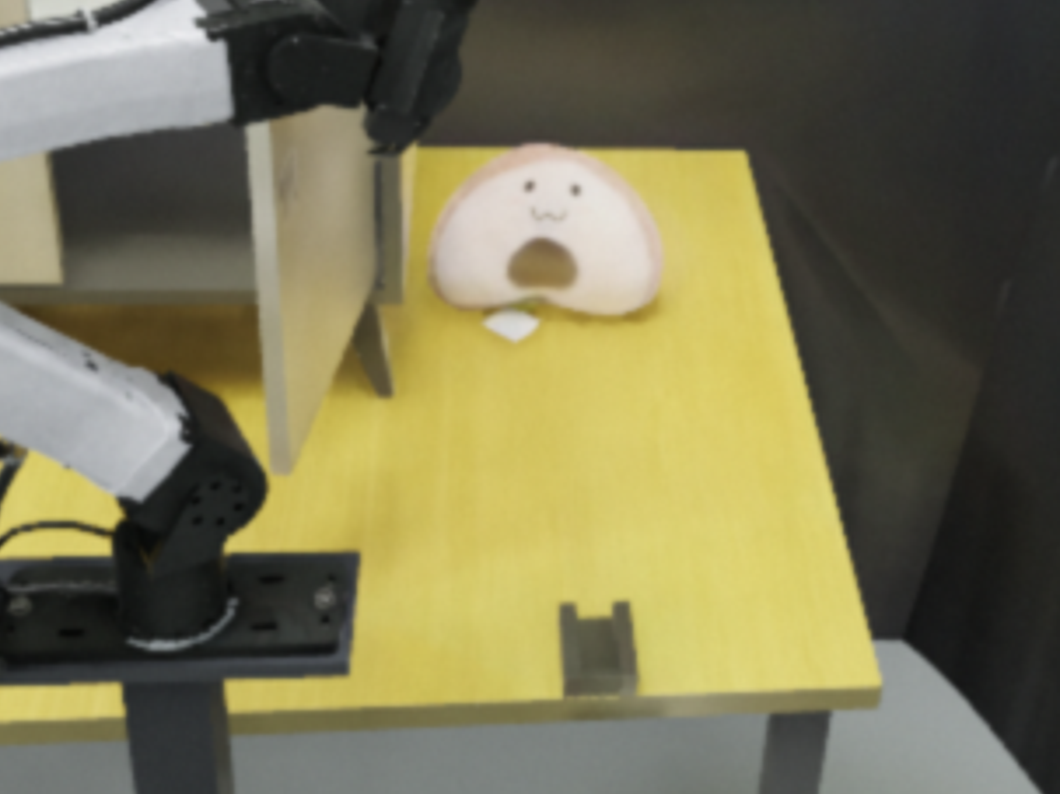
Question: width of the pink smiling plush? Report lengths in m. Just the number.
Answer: 0.15

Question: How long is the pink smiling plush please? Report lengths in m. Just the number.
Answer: 0.22

